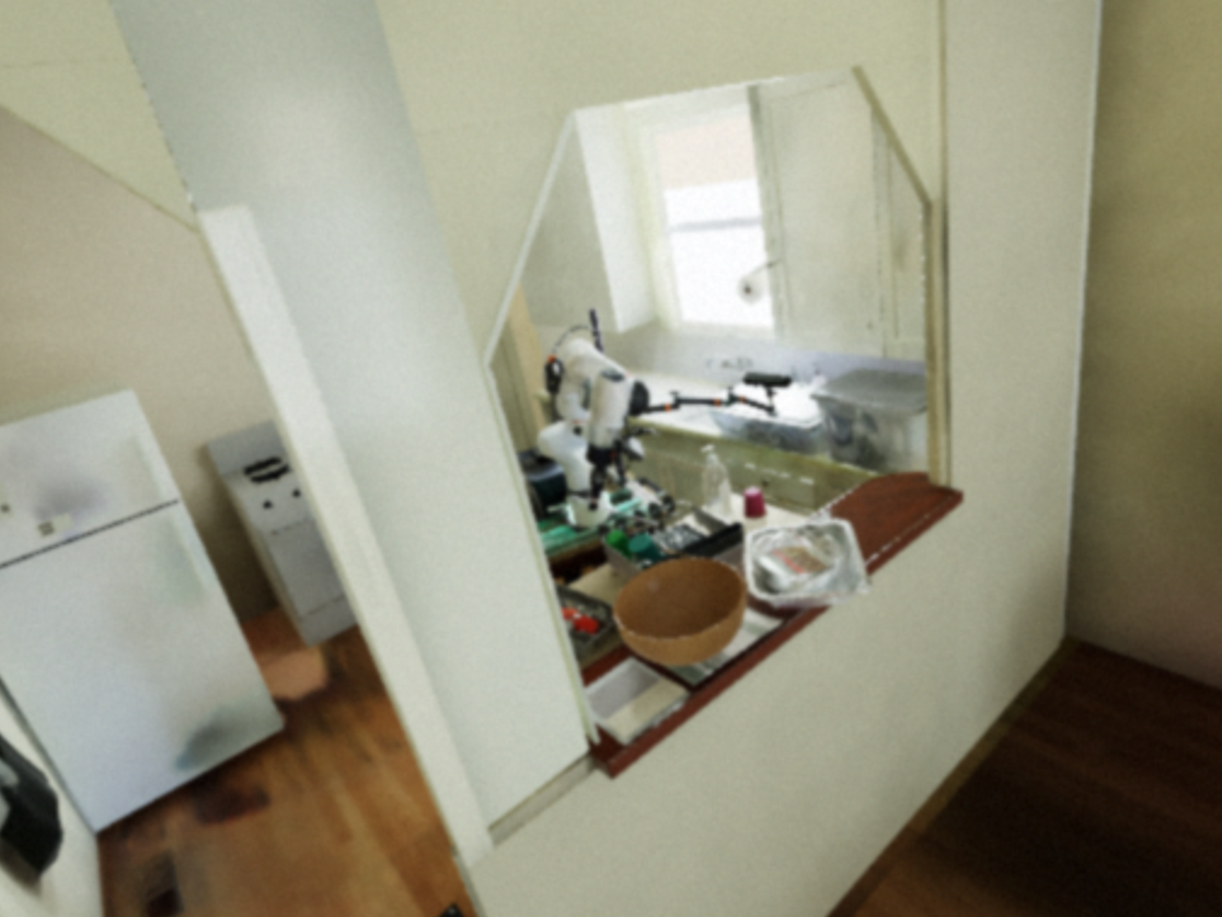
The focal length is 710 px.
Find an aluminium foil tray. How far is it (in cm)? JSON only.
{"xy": [850, 567], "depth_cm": 163.9}
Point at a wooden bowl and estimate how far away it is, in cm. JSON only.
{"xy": [690, 618], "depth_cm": 158.8}
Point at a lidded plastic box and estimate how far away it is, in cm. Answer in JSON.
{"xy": [872, 393], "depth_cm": 242.5}
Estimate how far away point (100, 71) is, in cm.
71.7
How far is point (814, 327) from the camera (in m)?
2.740
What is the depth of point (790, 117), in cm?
246.8
